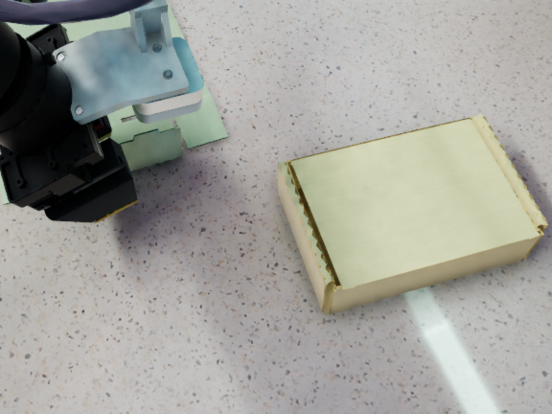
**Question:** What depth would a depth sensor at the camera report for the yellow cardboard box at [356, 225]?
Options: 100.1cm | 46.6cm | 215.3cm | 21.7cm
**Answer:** 46.6cm

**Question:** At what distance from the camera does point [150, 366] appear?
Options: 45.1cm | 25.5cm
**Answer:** 45.1cm

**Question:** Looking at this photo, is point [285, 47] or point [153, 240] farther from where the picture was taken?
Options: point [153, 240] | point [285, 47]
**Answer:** point [285, 47]

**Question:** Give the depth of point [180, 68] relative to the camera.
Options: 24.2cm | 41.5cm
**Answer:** 41.5cm

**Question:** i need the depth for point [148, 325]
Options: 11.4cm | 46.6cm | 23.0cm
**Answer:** 46.6cm

